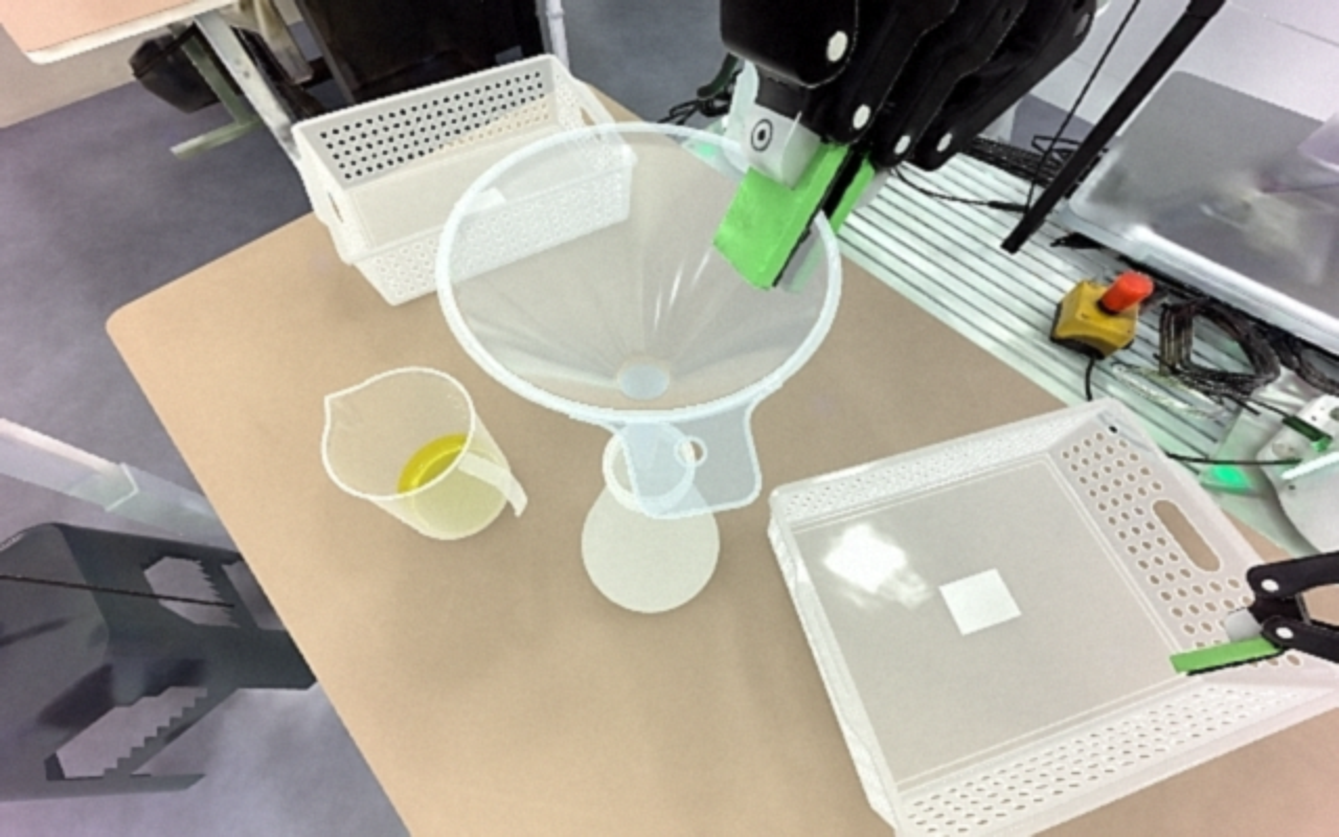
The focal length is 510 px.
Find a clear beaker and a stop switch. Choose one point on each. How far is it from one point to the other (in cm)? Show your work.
Clear beaker: pixel (419, 480), depth ≈ 39.9 cm
Stop switch: pixel (1107, 317), depth ≈ 63.0 cm
Offset across the image ≈ 76.1 cm
Depth offset = 63.0 − 39.9 = 23.1 cm
Distance = √(offset across the image² + depth offset²) = √(76.1² + 23.1²) = 79.5 cm
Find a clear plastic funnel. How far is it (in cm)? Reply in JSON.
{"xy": [536, 277], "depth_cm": 15.1}
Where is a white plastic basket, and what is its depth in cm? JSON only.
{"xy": [392, 201], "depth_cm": 56.5}
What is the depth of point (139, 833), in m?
0.996
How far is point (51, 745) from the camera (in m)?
0.740
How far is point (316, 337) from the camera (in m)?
0.482
